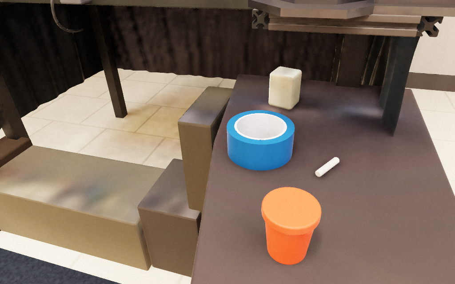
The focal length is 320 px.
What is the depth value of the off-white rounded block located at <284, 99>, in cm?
Roughly 60.9 centimeters.
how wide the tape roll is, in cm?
Roughly 9.7 centimeters.
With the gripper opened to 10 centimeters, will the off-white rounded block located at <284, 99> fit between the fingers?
Yes.
